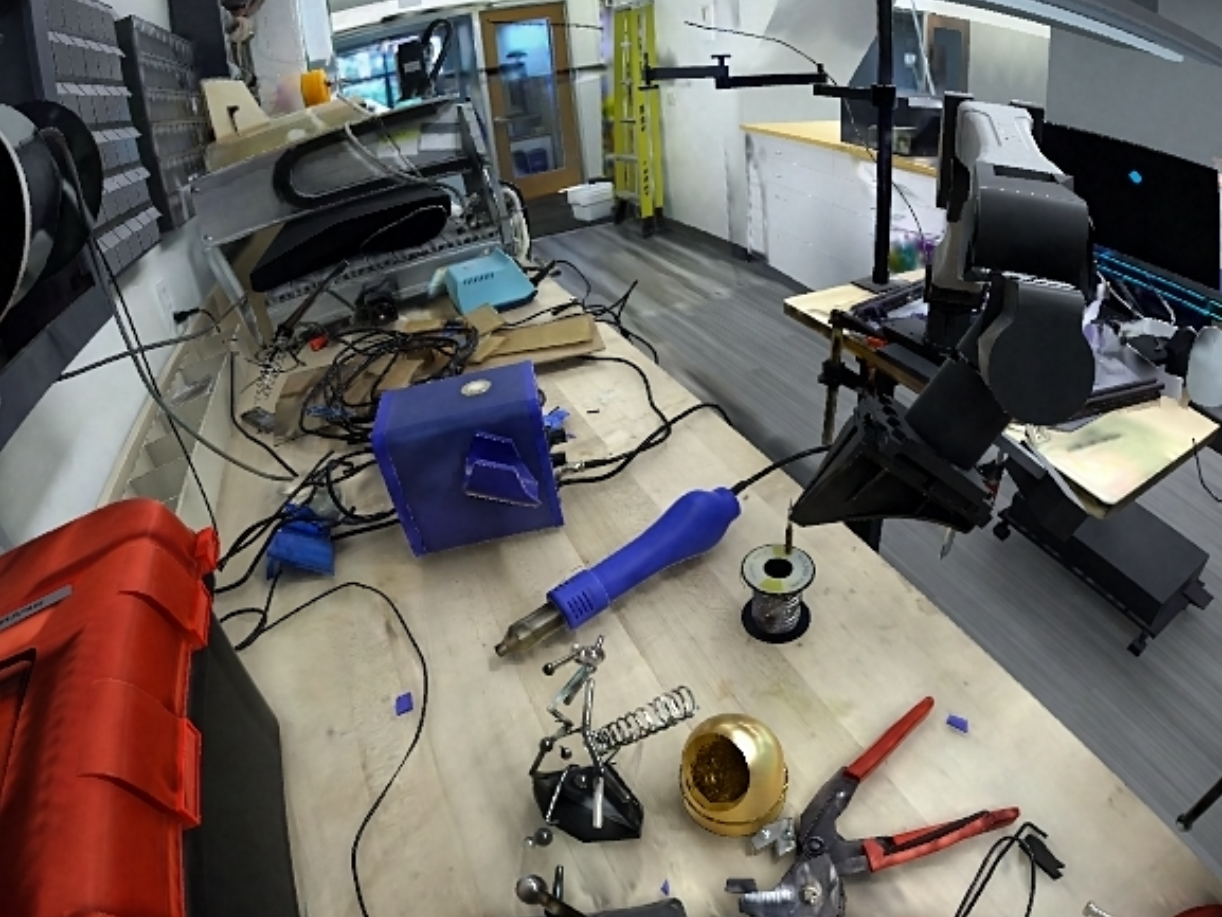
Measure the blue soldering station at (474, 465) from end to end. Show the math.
True size ≈ 15.5 cm
Endpoints: (455, 377), (490, 539)
Size in pixels = √((490 - 455)² + (539 - 377)²) = 166 px
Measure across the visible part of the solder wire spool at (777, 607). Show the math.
True size ≈ 7.7 cm
Endpoints: (777, 544), (777, 643)
Size in pixels = 643 - 544 = 99 px
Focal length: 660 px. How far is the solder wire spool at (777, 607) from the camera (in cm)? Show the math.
Depth = focal length · true size / size in pixels = 660 · 7.7 / 99 = 51.3 cm
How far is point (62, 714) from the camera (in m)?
0.19
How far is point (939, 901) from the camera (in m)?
0.33
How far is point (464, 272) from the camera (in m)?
1.06
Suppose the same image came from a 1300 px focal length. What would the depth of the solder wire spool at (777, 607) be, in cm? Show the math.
Depth = focal length · true size / size in pixels = 1300 · 7.7 / 99 = 101.1 cm
